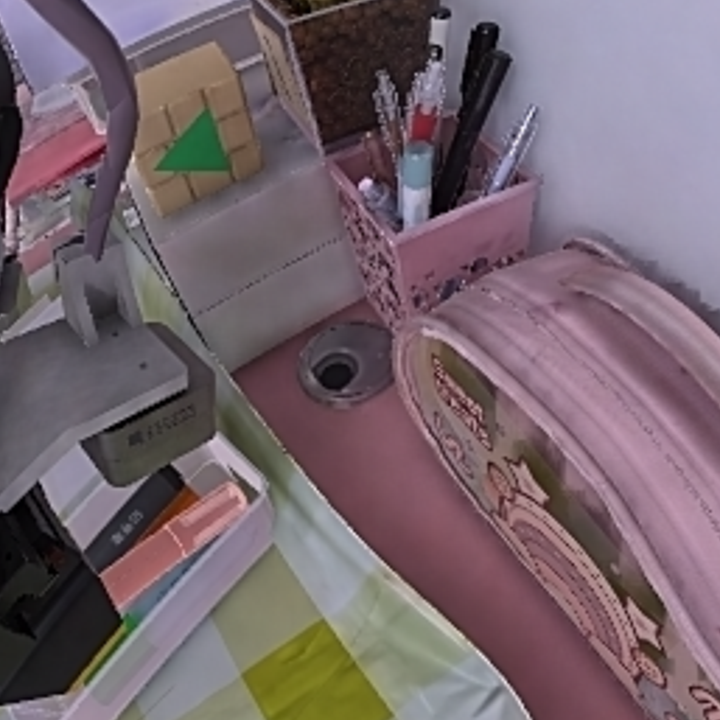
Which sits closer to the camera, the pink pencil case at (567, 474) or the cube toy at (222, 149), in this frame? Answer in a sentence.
For the pink pencil case at (567, 474) versus the cube toy at (222, 149), closer to the camera is the pink pencil case.
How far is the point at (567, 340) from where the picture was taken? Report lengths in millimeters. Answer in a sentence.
The depth of the point at (567, 340) is 210 mm.
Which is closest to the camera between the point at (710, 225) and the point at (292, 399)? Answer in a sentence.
Of the point at (292, 399) and the point at (710, 225), the one nearer the lens is the point at (710, 225).
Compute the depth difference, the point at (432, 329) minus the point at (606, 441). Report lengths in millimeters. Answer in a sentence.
The distance from the camera to the point at (432, 329) exceeds that to the point at (606, 441) by 46 mm.
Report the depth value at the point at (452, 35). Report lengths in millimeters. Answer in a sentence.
The point at (452, 35) appears at a camera distance of 281 mm.
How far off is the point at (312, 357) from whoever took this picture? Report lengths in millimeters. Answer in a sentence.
The z-distance from the camera to the point at (312, 357) is 357 mm.
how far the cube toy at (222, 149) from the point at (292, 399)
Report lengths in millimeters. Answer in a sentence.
A string stretched from the cube toy at (222, 149) to the point at (292, 399) would measure 135 mm.
